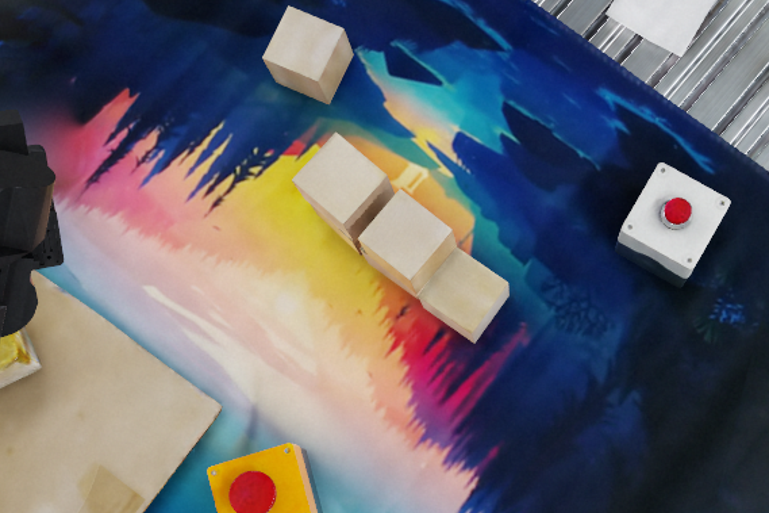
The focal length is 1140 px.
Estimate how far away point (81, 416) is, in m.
1.055
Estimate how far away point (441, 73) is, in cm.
111.9
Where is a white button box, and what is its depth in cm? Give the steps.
Position in the image: (689, 225)
Opposite edges: (635, 204), (706, 245)
Span in pixels = sqrt((706 - 635)^2 + (245 - 204)^2) = 82 px
True span: about 7.2 cm
Distance = focal length * true span / span in pixels = 1140 * 7.2 / 82 = 100.1 cm
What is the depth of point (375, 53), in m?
1.124
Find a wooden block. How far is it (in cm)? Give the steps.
Position in the image: (322, 60)
Opposite edges: (273, 37), (344, 72)
Span in pixels = sqrt((344 - 273)^2 + (72 - 37)^2) = 79 px
True span: about 7.9 cm
Distance = focal length * true span / span in pixels = 1140 * 7.9 / 79 = 114.0 cm
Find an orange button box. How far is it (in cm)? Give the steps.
Position in the image: (266, 479)
Opposite edges: (216, 509), (314, 480)
Span in pixels = sqrt((314 - 216)^2 + (509 - 480)^2) = 102 px
True span: about 9.2 cm
Distance = focal length * true span / span in pixels = 1140 * 9.2 / 102 = 102.8 cm
